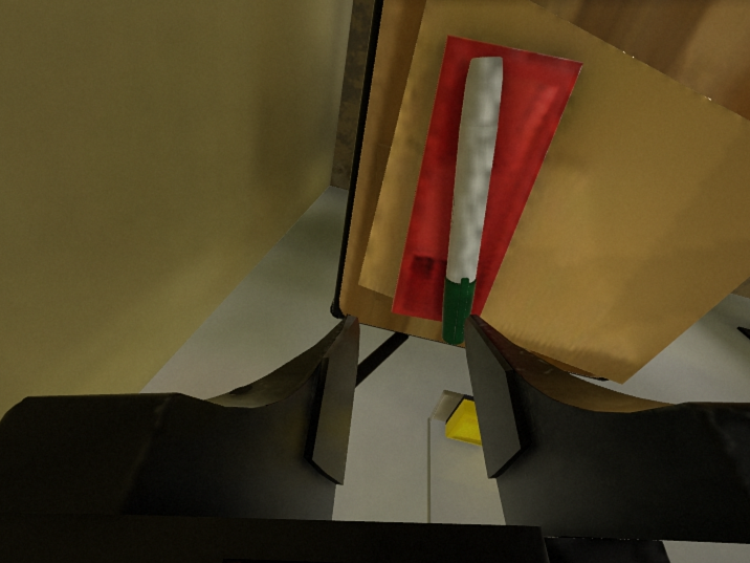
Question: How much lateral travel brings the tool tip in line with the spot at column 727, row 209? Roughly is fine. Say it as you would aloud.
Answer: Right seventeen centimetres.

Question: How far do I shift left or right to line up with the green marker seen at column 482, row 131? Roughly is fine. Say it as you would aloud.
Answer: Right three centimetres.

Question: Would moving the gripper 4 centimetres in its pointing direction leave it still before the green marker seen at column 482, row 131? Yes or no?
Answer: Yes.

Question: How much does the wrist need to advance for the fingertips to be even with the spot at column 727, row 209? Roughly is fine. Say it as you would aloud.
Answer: Seven centimetres.

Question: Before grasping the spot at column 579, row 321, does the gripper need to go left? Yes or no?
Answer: No.

